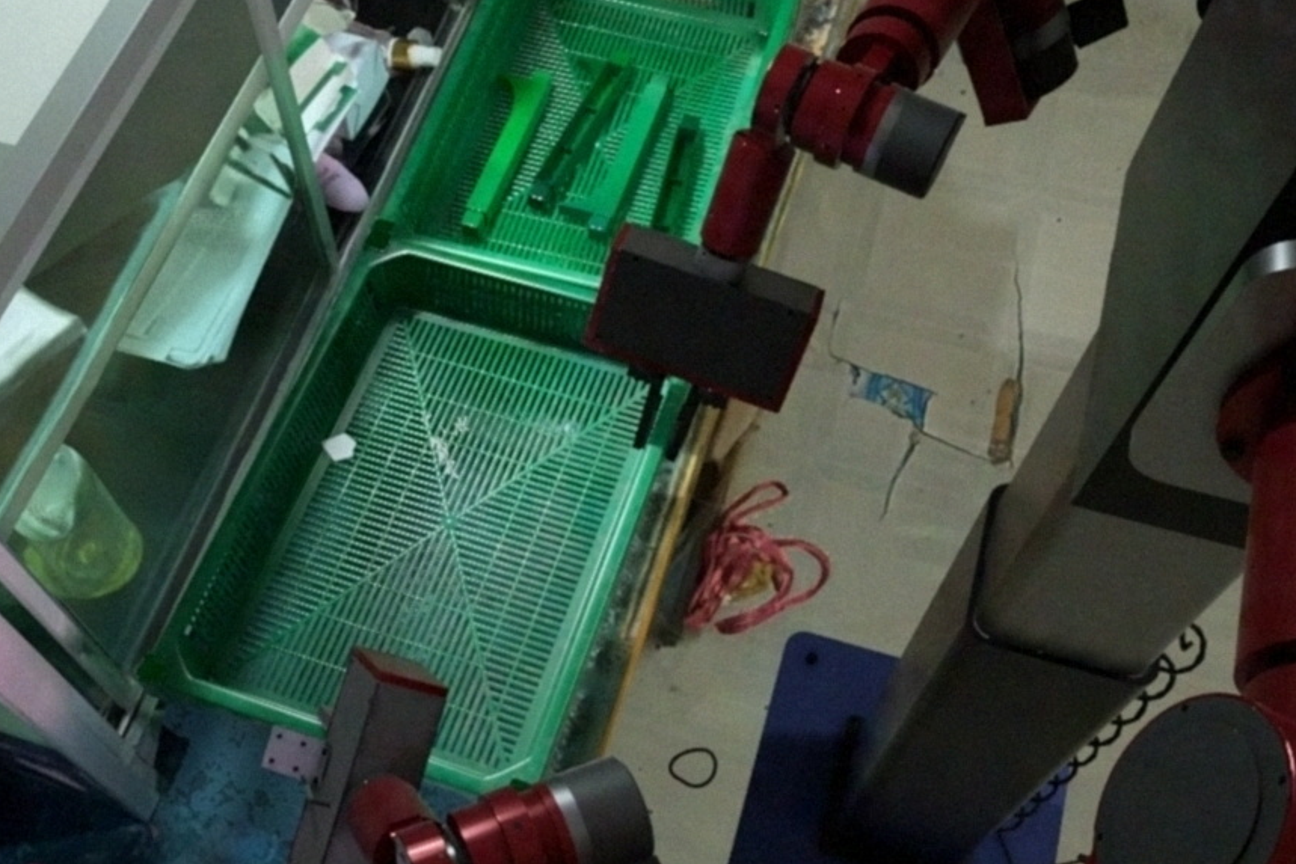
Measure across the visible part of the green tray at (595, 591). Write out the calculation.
Actual size: about 29.0 cm
Edge pixels: (258, 452), (617, 582)
Size in pixels = sqrt((617 - 258)^2 + (582 - 452)^2) = 382 px
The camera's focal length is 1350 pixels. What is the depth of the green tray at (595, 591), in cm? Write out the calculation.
Depth = focal length * actual size / size in pixels = 1350 * 29.0 / 382 = 102.5 cm
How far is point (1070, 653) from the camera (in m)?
1.161
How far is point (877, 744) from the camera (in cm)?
161.2
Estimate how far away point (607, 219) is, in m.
1.213
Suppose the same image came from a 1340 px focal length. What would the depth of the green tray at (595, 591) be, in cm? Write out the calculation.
Depth = focal length * actual size / size in pixels = 1340 * 29.0 / 382 = 101.7 cm
